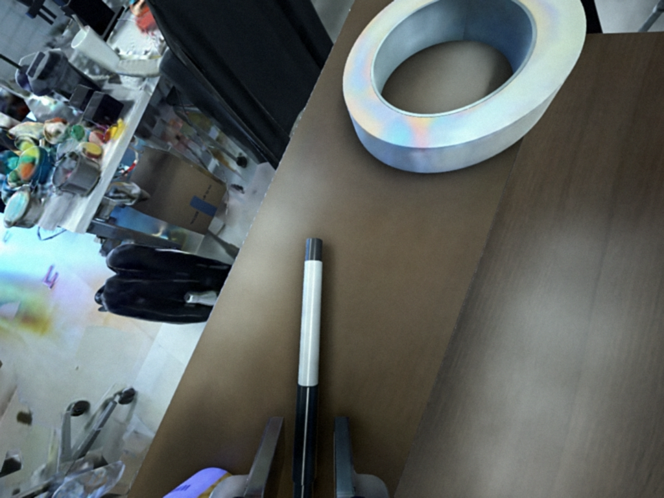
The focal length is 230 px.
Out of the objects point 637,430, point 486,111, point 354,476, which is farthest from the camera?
point 637,430

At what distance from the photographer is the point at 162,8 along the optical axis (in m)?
0.536

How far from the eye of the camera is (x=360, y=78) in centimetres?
14.0

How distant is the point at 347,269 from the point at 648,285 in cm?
24.7

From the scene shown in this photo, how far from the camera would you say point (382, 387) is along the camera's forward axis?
0.119 m

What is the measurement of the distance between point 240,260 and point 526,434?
0.267 metres

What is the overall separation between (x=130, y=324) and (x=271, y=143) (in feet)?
4.517

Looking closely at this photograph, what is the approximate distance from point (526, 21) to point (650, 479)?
305 mm

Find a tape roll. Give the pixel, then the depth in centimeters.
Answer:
(399, 34), 14.5 centimeters

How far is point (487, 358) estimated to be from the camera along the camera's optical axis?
0.691 feet

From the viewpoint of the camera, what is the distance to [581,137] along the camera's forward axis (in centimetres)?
22.5

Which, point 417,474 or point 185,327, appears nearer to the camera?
point 417,474

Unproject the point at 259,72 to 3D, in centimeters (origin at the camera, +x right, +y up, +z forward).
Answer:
(-23.6, 57.7, 76.6)

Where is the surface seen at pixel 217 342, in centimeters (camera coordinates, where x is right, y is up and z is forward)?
(-7.9, -6.4, 16.1)

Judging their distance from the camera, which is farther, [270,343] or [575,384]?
[575,384]

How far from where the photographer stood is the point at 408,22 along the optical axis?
14.1 centimetres

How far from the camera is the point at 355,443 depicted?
0.386 ft

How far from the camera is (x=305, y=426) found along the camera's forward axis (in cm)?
11.6

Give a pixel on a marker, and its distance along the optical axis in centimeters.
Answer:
(305, 363), 12.4 centimeters
